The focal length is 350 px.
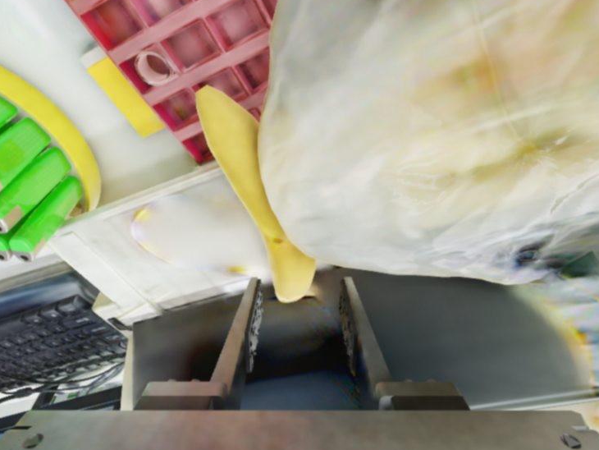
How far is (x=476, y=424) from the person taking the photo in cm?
9.9

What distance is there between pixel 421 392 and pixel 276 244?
0.113 metres

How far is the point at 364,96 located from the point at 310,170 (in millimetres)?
36

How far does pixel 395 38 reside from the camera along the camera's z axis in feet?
0.404

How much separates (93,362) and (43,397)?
0.134 metres

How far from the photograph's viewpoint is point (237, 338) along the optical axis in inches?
5.95

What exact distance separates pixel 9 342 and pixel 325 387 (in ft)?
1.201

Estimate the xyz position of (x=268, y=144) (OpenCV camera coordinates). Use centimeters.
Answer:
(-1.4, -3.5, 15.6)

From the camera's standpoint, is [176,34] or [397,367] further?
[397,367]

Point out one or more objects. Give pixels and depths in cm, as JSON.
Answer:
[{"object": "green lighter", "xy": [50, 217], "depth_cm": 22.6}, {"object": "small ring", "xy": [153, 77], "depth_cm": 20.8}]

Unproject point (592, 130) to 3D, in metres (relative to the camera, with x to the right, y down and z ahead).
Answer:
(0.124, -0.040, 0.148)

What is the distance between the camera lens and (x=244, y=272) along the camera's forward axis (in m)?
0.266

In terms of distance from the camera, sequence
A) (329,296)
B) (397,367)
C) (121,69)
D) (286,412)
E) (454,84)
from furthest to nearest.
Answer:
1. (329,296)
2. (397,367)
3. (121,69)
4. (454,84)
5. (286,412)

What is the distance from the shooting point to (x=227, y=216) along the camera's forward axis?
23.1 centimetres

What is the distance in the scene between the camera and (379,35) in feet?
0.407

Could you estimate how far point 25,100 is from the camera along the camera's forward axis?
222 millimetres

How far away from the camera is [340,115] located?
0.138 m

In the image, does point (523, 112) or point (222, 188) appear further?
point (222, 188)
